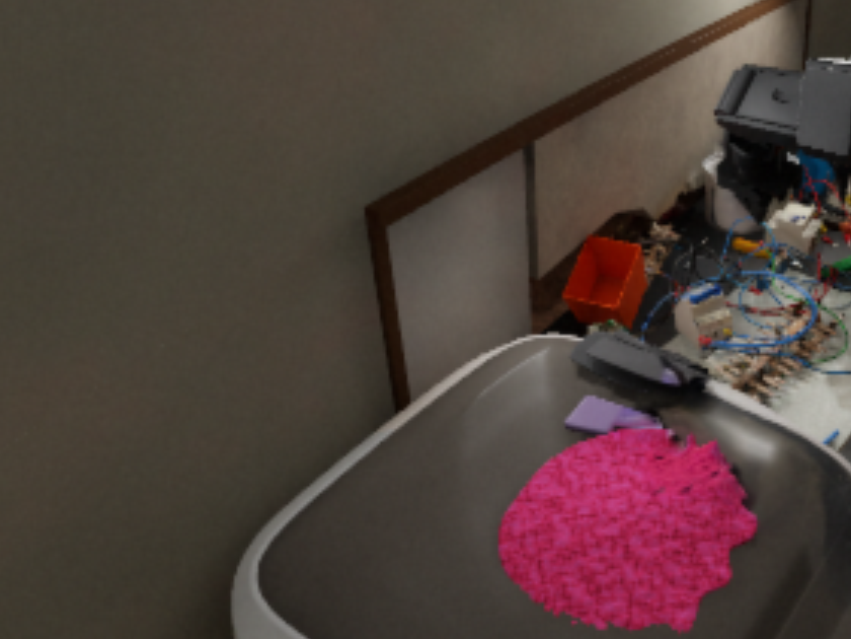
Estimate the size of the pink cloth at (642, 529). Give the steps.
Actual size ≈ 23.7 cm
Opposite edges: (501, 524), (753, 534)
Size in pixels = √((753 − 501)² + (534 − 524)²) = 252 px
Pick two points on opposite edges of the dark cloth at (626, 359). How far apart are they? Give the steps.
Actual size ≈ 15.9 cm
Opposite edges: (581, 341), (701, 391)
Size in pixels = √((701 − 581)² + (391 − 341)²) = 130 px
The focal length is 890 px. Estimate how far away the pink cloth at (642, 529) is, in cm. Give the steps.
Distance from the camera = focal length × actual size / size in pixels = 890 × 23.7 / 252 = 83.7 cm
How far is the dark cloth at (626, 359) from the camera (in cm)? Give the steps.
Distance from the camera = focal length × actual size / size in pixels = 890 × 15.9 / 130 = 108.9 cm
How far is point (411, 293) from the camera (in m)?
1.070
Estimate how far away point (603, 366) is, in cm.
101.8
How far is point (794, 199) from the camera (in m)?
1.681
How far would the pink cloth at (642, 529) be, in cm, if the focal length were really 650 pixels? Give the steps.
Distance from the camera = focal length × actual size / size in pixels = 650 × 23.7 / 252 = 61.1 cm
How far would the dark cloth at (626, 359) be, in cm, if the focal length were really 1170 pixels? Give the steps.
Distance from the camera = focal length × actual size / size in pixels = 1170 × 15.9 / 130 = 143.1 cm
